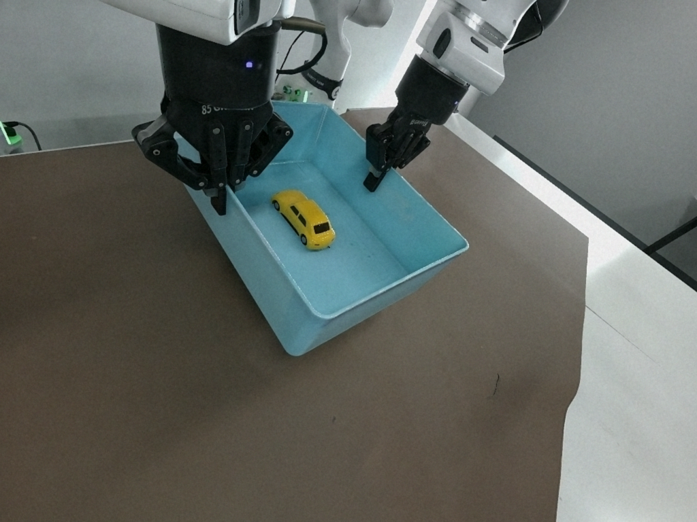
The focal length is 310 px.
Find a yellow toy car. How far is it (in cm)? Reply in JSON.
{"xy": [308, 228], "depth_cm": 40.5}
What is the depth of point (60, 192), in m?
0.395
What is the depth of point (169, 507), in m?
0.254
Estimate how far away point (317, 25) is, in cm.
24.2
